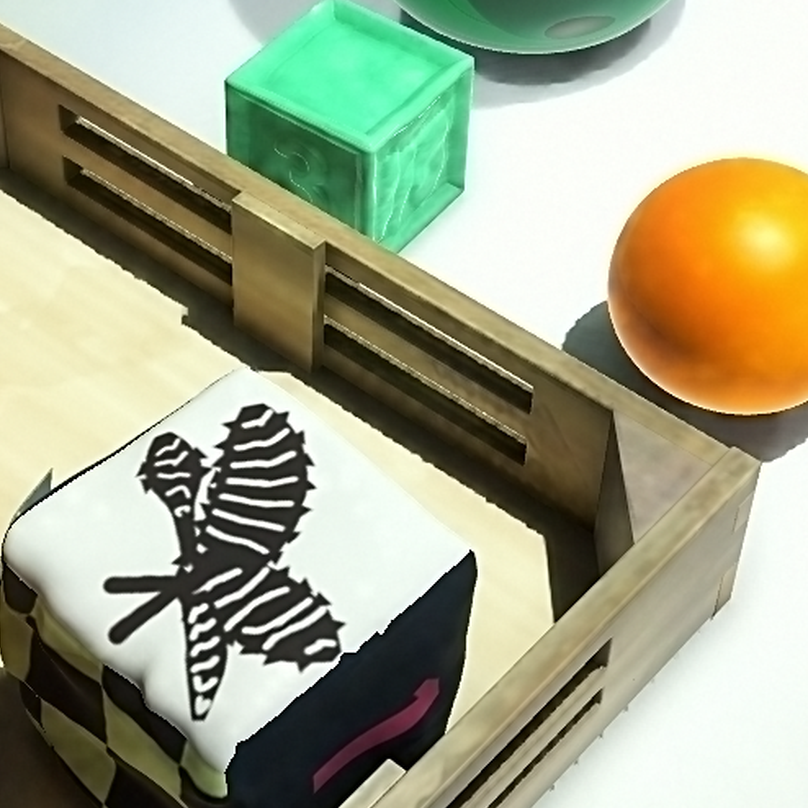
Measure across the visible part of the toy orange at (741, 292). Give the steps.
Real size ≈ 6.9 cm
Opposite edges: (741, 157), (741, 413)
Size in the image = 413 − 157 = 256 px
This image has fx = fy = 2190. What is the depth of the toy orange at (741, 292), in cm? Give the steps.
Depth = focal length × real size / size in the image = 2190 × 6.9 / 256 = 59.0 cm
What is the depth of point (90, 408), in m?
0.62
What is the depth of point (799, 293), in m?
0.57
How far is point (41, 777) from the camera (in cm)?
53.6
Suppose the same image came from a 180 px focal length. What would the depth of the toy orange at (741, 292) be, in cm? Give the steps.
Depth = focal length × real size / size in the image = 180 × 6.9 / 256 = 4.9 cm
